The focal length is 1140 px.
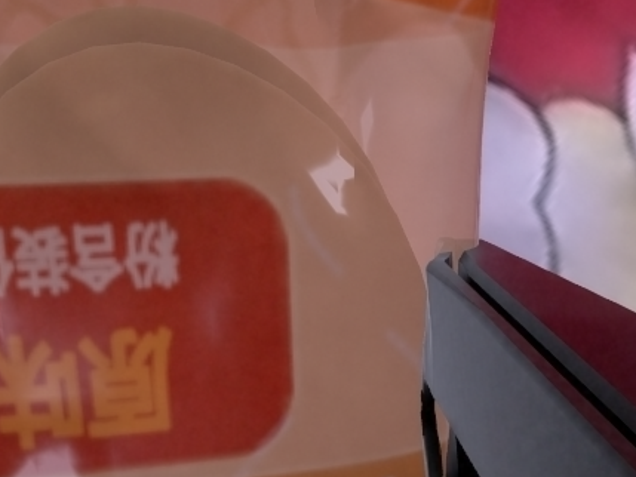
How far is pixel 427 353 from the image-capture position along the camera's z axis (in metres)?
0.078

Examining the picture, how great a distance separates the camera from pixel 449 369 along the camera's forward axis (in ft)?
0.226

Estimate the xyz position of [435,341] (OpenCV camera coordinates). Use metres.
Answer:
(0.007, 0.007, 0.073)

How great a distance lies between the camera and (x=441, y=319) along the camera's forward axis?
0.071 meters

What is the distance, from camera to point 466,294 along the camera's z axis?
0.215 feet

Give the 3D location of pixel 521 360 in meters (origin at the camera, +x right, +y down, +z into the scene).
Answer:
(0.009, 0.006, 0.054)

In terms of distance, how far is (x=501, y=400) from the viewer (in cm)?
5.7

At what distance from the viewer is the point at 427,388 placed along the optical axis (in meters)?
0.081

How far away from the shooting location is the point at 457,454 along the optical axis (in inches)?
3.15

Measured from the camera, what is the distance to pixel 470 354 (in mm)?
63

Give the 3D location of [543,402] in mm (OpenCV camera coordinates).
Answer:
(10, 7, 50)

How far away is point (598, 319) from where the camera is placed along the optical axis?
0.198 feet
